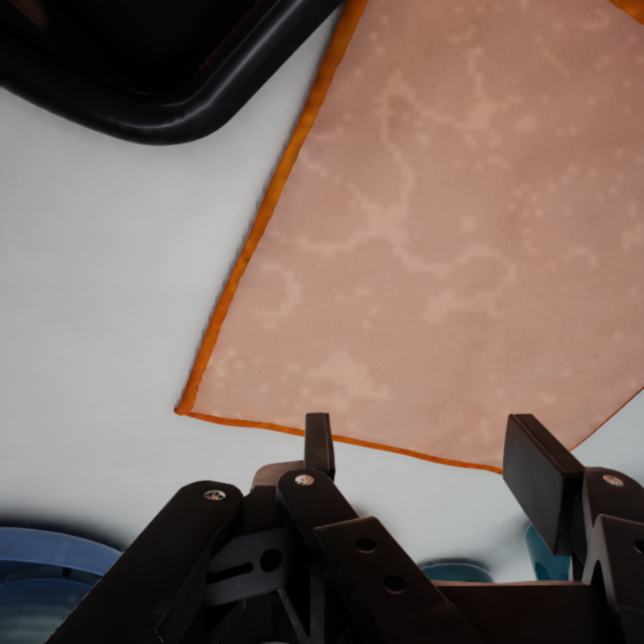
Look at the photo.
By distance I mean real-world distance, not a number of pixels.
straight-line distance point (118, 189) to point (80, 217) - 2.2 cm
closer to viewer point (461, 435) vs point (80, 217) - Point (80, 217)
which farther point (589, 415) vs point (382, 516) - Point (382, 516)
sensor-to-point (118, 189) distance - 22.7 cm
